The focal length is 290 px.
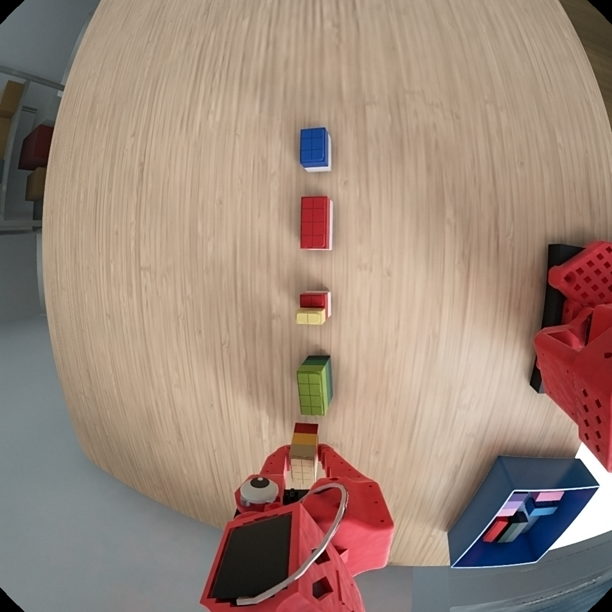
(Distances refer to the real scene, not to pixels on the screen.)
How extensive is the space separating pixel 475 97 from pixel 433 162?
6.6cm

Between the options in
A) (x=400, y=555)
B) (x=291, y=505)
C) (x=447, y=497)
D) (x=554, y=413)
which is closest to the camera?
(x=291, y=505)

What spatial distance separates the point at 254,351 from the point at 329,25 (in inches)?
10.56

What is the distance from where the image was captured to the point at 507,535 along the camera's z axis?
0.158 metres

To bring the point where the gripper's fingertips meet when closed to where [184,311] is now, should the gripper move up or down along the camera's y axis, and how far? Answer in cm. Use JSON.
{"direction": "up", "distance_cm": 9.6}

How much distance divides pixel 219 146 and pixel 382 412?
0.765 feet

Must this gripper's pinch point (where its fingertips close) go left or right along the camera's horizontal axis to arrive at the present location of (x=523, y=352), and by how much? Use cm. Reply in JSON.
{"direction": "right", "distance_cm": 15.5}

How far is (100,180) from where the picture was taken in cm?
22.9

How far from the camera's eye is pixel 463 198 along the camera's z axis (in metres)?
0.153

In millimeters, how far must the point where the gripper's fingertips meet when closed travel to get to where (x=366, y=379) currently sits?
68

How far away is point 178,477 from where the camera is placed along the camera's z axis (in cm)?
26.7

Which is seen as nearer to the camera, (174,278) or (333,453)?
(333,453)

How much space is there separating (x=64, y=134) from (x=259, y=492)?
0.464m

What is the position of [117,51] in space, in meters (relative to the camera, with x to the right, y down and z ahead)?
(-0.240, -0.325, 0.202)

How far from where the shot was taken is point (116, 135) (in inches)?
8.51

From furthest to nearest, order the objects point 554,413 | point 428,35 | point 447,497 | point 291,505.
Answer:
point 447,497, point 554,413, point 428,35, point 291,505

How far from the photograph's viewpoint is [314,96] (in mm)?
165

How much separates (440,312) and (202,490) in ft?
0.982

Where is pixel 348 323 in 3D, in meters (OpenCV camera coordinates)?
(0.028, 0.012, 0.187)

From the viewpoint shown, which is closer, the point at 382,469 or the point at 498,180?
the point at 498,180

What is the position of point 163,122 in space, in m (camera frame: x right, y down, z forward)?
(-0.128, -0.165, 0.199)

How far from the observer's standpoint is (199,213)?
7.98 inches

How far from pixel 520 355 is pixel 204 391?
25.0cm

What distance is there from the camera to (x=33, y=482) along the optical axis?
0.243 metres

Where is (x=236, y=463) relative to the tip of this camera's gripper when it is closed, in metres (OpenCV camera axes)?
(-0.060, 0.048, 0.052)

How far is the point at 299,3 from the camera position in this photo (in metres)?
0.148

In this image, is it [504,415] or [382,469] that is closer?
[504,415]
